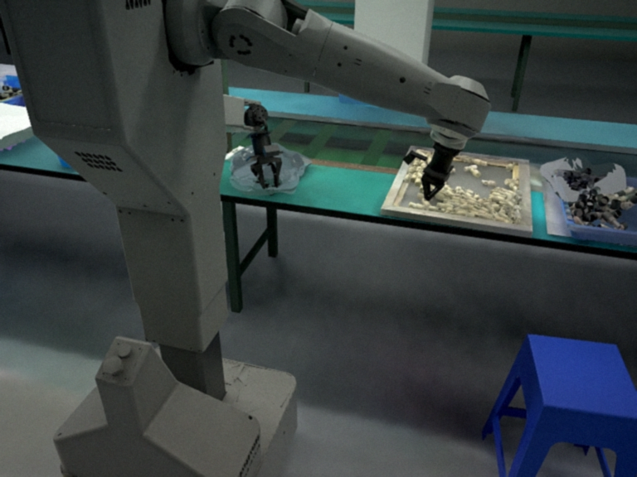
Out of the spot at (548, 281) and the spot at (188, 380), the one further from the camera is the spot at (548, 281).
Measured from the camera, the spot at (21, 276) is 2.51 m away.
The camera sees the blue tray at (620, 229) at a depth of 1.41 m.
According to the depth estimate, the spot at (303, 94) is 2.58 m from the camera.
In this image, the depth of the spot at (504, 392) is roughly 1.61 m.
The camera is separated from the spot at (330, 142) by 2.05 m.
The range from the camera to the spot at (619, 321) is 2.28 m.
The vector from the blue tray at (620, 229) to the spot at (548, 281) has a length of 1.18 m.
